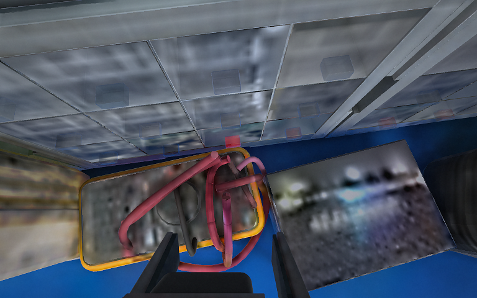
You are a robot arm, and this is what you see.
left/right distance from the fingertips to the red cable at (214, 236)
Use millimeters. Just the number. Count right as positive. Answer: -12
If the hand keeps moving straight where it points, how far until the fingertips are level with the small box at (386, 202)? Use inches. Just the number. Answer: 2
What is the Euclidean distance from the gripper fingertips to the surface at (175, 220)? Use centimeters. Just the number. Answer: 7
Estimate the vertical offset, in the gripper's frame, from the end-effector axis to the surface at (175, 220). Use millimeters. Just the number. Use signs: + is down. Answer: 14
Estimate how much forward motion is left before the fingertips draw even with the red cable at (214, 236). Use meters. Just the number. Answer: 0.04
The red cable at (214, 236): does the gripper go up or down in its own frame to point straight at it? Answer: down
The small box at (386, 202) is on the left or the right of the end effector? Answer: right
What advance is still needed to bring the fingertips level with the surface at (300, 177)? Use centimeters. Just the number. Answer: 7
